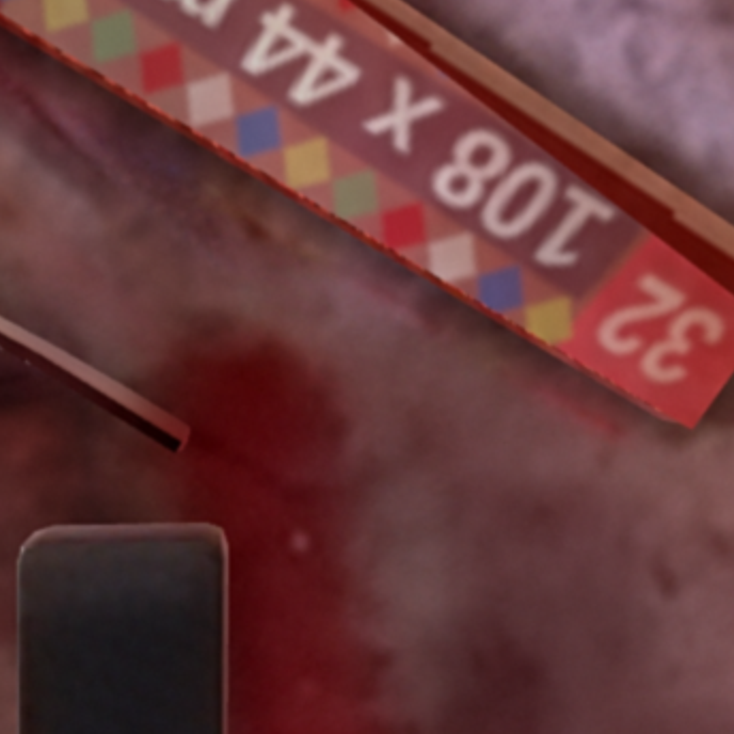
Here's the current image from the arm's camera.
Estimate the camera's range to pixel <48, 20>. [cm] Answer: That's 8.2 centimeters.
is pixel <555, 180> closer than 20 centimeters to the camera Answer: Yes.
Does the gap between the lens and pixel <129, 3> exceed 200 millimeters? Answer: No.
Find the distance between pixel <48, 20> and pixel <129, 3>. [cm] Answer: About 1.0 centimeters apart.
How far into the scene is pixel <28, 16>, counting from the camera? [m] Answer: Maybe 0.081 meters.
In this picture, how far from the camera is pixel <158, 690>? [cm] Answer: Depth: 6.2 centimeters.
